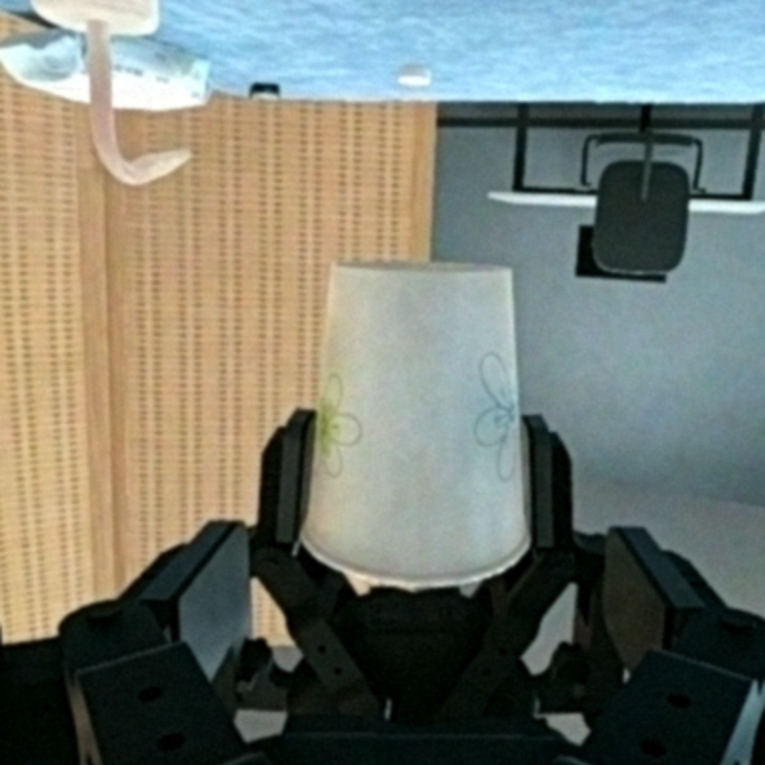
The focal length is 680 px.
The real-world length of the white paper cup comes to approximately 87 mm.
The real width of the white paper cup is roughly 59 mm.
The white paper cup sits 185 mm from the camera.
